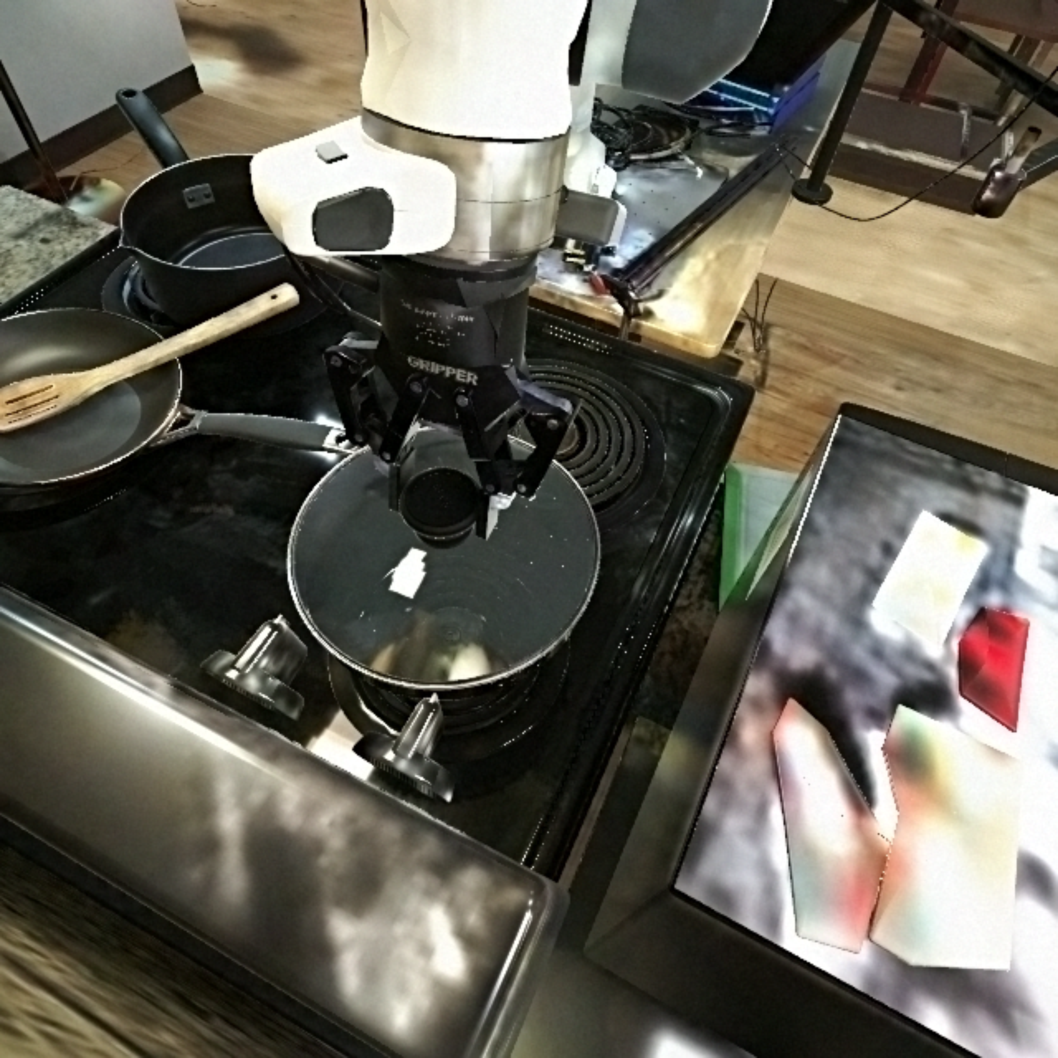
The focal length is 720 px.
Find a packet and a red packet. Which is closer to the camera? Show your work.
Packet: pixel (938, 872), depth ≈ 27.4 cm
Red packet: pixel (991, 670), depth ≈ 32.5 cm
Comparison: 27.4 < 32.5
Closer: packet
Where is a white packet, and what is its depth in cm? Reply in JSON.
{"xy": [915, 600], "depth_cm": 34.6}
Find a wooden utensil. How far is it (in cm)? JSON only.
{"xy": [35, 394], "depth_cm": 65.6}
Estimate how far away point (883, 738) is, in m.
0.31
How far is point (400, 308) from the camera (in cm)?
33.1
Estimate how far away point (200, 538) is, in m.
0.62
